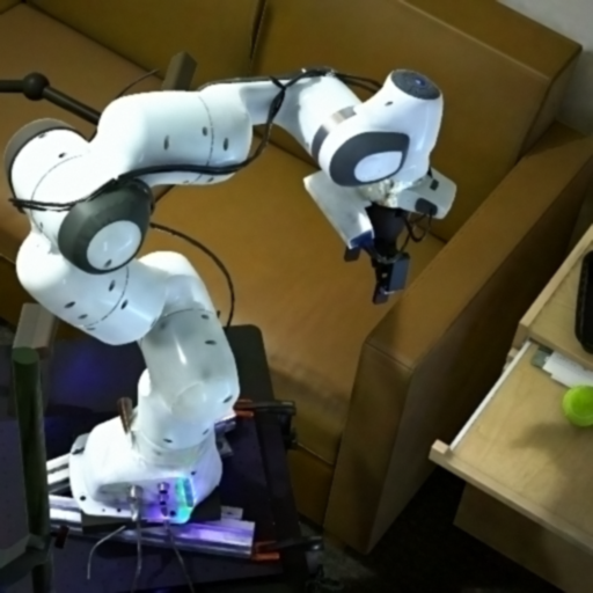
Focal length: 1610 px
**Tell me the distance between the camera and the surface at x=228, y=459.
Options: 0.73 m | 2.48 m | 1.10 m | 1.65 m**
2.48 m

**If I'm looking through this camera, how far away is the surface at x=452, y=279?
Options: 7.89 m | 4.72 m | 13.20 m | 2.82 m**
2.82 m

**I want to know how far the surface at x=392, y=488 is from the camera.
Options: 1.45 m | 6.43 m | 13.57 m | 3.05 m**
3.05 m

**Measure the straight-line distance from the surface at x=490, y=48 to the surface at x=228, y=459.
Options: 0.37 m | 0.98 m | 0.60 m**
0.98 m

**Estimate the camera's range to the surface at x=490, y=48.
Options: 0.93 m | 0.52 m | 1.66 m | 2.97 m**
2.97 m

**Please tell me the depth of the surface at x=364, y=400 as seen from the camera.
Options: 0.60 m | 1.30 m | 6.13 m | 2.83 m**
2.83 m

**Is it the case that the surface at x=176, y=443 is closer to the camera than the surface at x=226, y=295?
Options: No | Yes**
Yes

